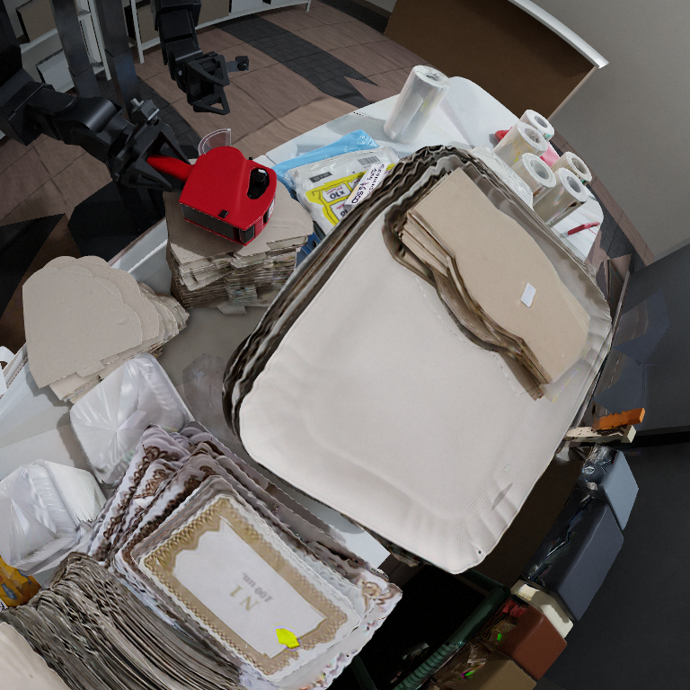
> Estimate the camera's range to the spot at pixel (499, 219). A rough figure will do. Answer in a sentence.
The depth is 30 cm.
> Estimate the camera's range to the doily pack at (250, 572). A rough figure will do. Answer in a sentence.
The depth is 30 cm.
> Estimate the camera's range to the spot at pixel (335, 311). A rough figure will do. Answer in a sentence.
The depth is 29 cm.
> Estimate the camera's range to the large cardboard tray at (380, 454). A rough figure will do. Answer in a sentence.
The depth is 28 cm.
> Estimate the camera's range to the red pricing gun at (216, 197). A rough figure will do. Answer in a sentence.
The depth is 43 cm.
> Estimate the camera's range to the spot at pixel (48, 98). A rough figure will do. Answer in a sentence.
The depth is 30 cm.
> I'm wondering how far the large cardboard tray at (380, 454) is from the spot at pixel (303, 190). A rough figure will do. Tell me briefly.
Best guess: 44 cm.
